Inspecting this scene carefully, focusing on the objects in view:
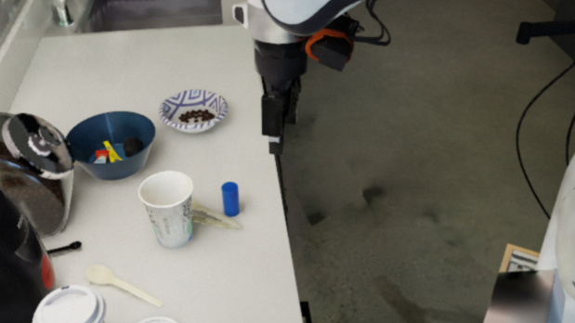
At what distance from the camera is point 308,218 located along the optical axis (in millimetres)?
2311

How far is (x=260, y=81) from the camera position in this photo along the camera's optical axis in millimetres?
1425

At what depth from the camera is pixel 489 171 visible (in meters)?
2.531

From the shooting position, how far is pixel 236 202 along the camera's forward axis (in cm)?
103.9

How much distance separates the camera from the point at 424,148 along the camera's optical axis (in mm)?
2664

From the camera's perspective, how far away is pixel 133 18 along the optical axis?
2214 millimetres

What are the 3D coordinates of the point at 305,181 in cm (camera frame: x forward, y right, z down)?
(248.8, 7.5, 8.5)

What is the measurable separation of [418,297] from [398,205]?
1.520ft

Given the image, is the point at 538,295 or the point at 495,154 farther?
the point at 495,154

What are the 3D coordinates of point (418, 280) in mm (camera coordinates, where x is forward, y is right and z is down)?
(2061, 463, 422)

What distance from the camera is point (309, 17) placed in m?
0.627

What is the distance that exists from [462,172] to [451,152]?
0.138 meters

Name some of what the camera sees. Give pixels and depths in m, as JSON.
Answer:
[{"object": "blue cylinder", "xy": [231, 206], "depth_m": 1.038}, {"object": "paper cup", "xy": [164, 215], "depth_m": 0.930}]

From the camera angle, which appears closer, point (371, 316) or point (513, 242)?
point (371, 316)

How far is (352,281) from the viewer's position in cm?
206.0

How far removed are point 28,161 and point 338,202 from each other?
1.597 meters

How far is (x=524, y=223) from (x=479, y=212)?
170 millimetres

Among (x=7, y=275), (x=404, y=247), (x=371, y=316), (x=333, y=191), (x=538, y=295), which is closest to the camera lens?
(x=538, y=295)
